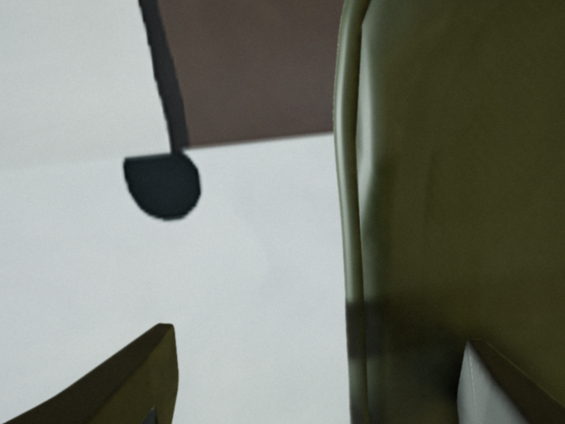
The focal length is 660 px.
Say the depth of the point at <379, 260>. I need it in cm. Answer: approximately 10.9 centimeters
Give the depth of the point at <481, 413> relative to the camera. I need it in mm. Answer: approximately 100 millimeters
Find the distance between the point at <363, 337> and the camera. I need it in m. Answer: approximately 0.112 meters
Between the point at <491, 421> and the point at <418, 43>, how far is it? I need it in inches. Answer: approximately 2.3 inches
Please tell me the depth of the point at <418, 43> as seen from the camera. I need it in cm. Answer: approximately 10.2 centimeters
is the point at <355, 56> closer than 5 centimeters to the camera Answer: no
